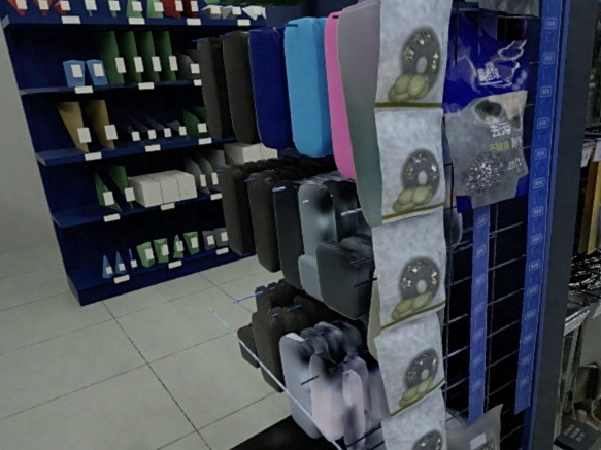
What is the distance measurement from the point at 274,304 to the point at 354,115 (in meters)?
0.838

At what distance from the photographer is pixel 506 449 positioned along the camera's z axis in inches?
39.07

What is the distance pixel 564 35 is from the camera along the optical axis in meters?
0.698

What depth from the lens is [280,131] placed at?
3.262ft

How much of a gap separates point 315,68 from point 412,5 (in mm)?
346

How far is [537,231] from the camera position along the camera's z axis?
760 mm

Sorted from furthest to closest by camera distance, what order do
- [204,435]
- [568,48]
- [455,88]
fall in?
[204,435] → [568,48] → [455,88]

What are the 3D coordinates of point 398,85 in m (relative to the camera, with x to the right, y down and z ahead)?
(0.109, -0.153, 0.535)

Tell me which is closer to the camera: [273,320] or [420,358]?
[420,358]

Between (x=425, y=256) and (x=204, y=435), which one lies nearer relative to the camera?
(x=425, y=256)

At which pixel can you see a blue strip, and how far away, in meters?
(544, 78), 0.686 meters

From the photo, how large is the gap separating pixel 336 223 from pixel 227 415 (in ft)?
4.327

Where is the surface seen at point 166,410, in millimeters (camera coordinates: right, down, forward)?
(-533, 754, 2067)

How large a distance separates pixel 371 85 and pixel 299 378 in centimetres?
72.4

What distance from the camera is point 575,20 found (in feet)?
2.312

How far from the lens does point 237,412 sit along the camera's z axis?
199.9cm

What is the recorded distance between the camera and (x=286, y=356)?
3.776 ft

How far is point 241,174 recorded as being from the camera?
4.183ft
